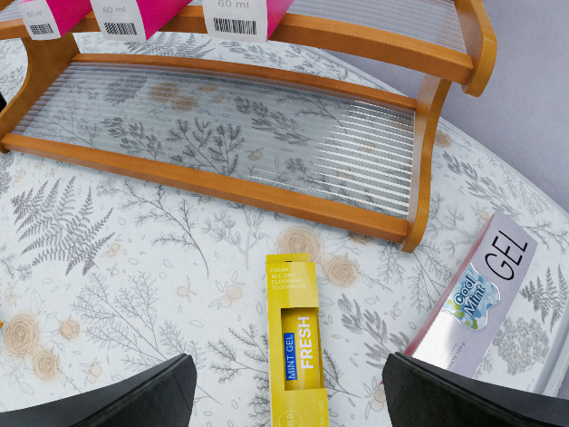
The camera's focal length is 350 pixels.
The yellow toothpaste box at pixel (x=295, y=344) or the brown wooden shelf at pixel (x=175, y=114): which one is farther away from the camera? Answer in a sentence.
Answer: That's the brown wooden shelf.
Point (x=40, y=224) or point (x=281, y=334): which one is farther away from the camera? Answer in a sentence.
Answer: That's point (x=40, y=224).
Point (x=488, y=168) or point (x=448, y=292): which one is farther away from the camera? Answer in a sentence.
Answer: That's point (x=488, y=168).
Point (x=51, y=364) or point (x=564, y=210): which one is farther away from the camera? Answer in a sentence.
Answer: That's point (x=564, y=210).
i need the depth for point (x=152, y=233)
Use millimeters. Answer in a sentence.
Answer: That's 299 millimetres.
So how far is the yellow toothpaste box at pixel (x=295, y=344) from point (x=281, y=334)? Use millimeters. Tell me briefly.
Answer: About 14 millimetres, straight-line.
